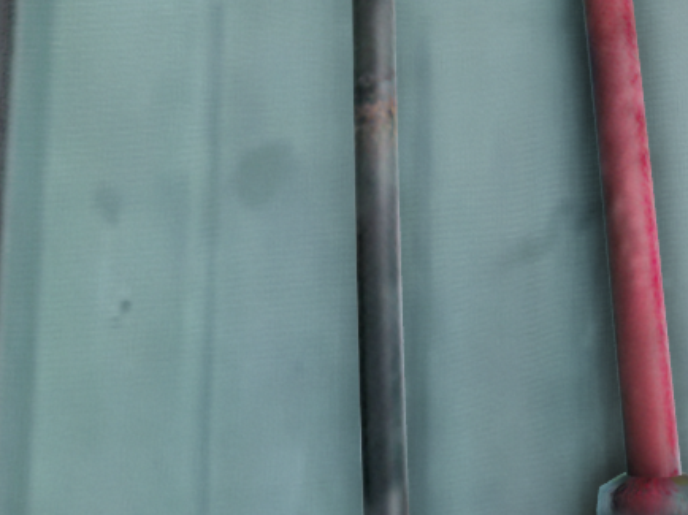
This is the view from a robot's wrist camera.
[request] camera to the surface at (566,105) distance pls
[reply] Approximately 11.6 centimeters
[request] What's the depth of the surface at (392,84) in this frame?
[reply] Approximately 8.5 centimeters
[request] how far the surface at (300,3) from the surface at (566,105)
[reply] Approximately 5.2 centimeters
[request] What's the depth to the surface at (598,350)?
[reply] Approximately 10.8 centimeters
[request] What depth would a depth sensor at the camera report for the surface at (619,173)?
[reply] Approximately 10.2 centimeters
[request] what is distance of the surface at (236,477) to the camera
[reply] Approximately 10.6 centimeters
